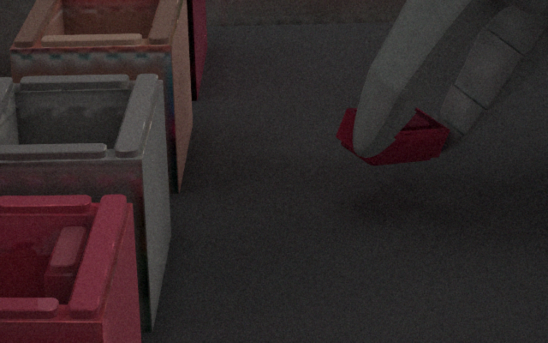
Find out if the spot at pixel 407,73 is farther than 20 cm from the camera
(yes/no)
Yes
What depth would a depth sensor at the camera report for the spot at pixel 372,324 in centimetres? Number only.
44.2
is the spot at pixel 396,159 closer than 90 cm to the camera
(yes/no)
Yes
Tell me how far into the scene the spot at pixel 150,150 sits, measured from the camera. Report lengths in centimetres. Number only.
44.4
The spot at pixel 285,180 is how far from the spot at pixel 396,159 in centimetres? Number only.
4.5
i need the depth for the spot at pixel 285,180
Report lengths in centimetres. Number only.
53.5
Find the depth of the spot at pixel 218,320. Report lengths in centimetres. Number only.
44.7
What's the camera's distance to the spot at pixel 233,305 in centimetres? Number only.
45.4
